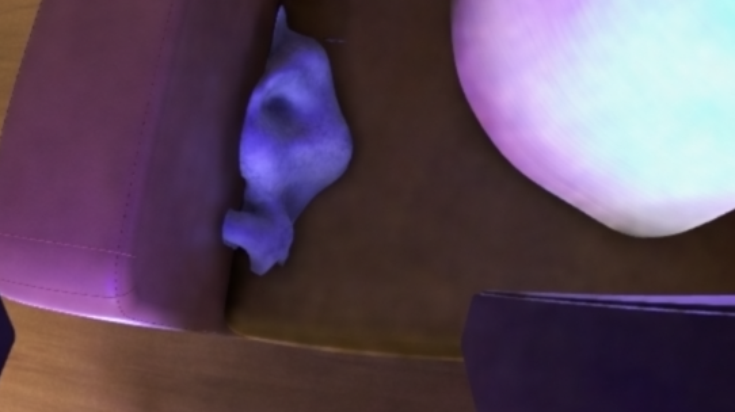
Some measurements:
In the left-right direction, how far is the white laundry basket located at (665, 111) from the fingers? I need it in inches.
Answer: Right: 7.8 inches
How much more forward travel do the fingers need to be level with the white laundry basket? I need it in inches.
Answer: 7.2 inches
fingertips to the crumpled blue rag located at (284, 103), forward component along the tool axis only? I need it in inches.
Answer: 15.9 inches
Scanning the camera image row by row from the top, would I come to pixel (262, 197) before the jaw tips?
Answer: Yes
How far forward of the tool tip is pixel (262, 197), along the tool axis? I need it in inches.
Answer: 13.5 inches
